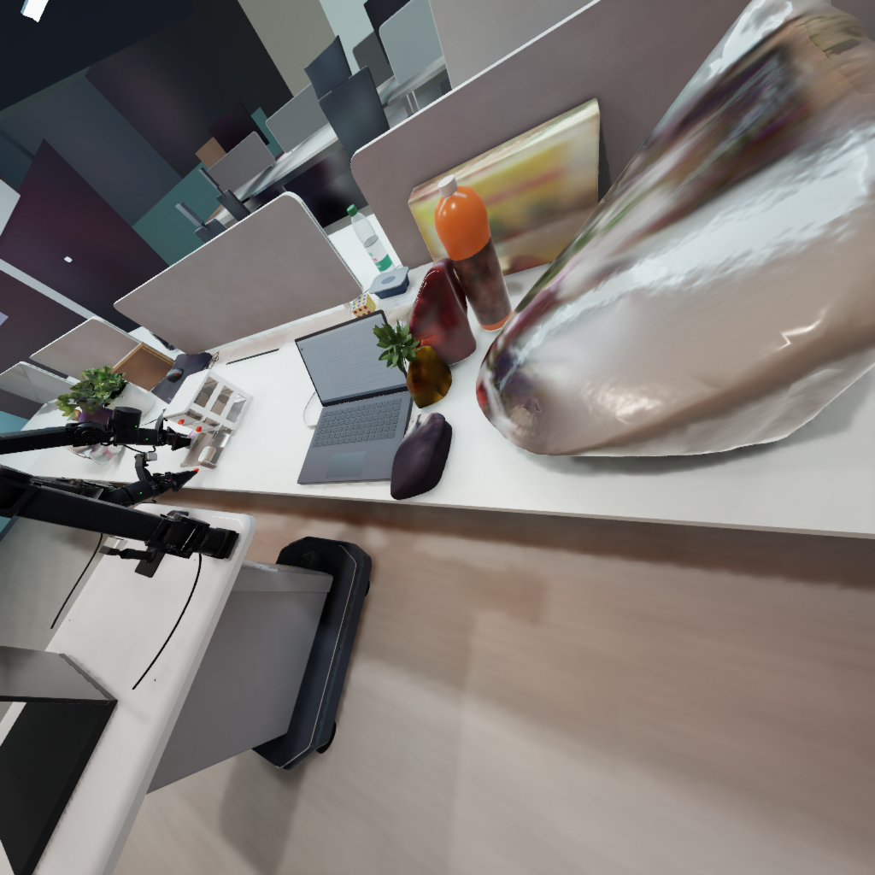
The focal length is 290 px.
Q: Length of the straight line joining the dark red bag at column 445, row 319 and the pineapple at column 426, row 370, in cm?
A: Roughly 11.1 centimetres.
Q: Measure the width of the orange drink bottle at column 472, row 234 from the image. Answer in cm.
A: Roughly 8.6 centimetres.
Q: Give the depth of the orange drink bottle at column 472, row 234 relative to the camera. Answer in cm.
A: Roughly 50.2 centimetres.
